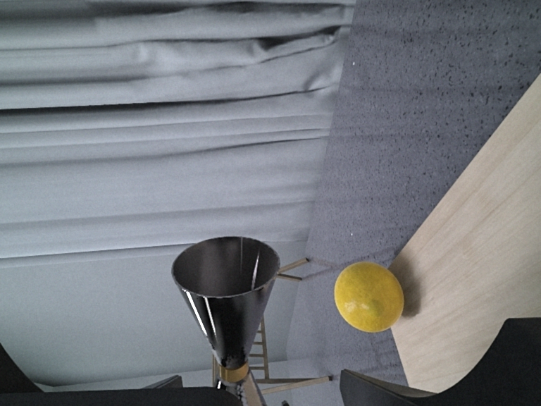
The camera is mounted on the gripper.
Prompt: Q: distance between the silver metal jigger near (221, 292) and the yellow lemon near (382, 298)?
Response: About 19.1cm apart.

Prompt: Depth reading at the wooden rack near (307, 383)?
Response: 73.0cm or so.

Prompt: Distance of the yellow lemon near (382, 298) from the lens?
Response: Looks like 27.4cm.

Prompt: Depth-wise, which is further back, the silver metal jigger near (221, 292) or the spot at (368, 391)?
Response: That would be the silver metal jigger near (221, 292).

Prompt: Give the depth of the spot at (173, 86) relative to the camera.
Response: The depth is 49.7cm.

Prompt: Which one is farther, camera-wise: the spot at (475, 276) or the spot at (210, 18)?
Response: It's the spot at (210, 18).

Prompt: Which one is more in the foreground, the spot at (65, 46) or the spot at (256, 210)?
Response: The nearer one is the spot at (65, 46).

Prompt: For this image, determine the depth of the spot at (220, 367).
Response: The spot at (220, 367) sits about 12.8cm away.

